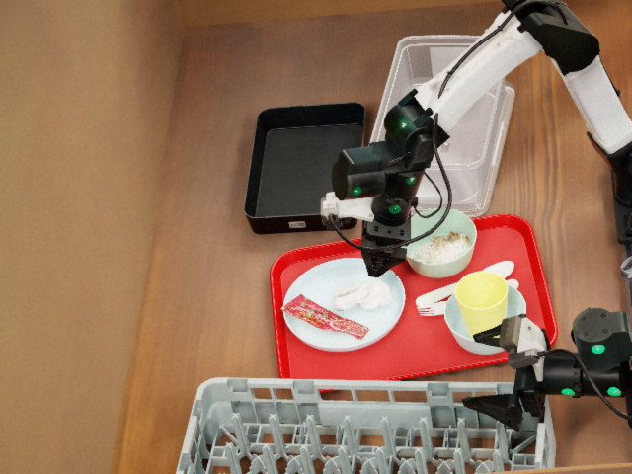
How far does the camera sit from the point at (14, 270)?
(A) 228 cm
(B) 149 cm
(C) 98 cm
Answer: (A) 228 cm
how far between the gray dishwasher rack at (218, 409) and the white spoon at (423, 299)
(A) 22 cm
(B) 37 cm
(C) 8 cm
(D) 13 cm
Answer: (B) 37 cm
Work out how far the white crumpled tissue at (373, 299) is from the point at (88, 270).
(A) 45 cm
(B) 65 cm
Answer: (A) 45 cm
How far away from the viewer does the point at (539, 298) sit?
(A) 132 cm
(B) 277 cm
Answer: (B) 277 cm
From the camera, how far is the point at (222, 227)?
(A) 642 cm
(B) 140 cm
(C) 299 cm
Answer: (C) 299 cm
